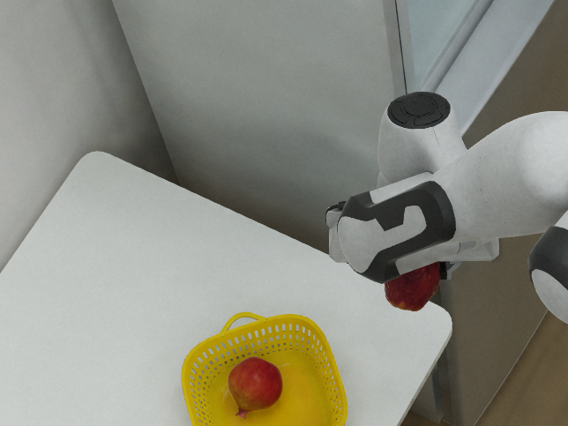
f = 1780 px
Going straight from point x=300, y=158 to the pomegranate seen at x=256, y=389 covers one foot.
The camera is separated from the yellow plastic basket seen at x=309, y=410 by eight feet.
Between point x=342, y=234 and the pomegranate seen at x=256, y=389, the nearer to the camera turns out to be point x=342, y=234.
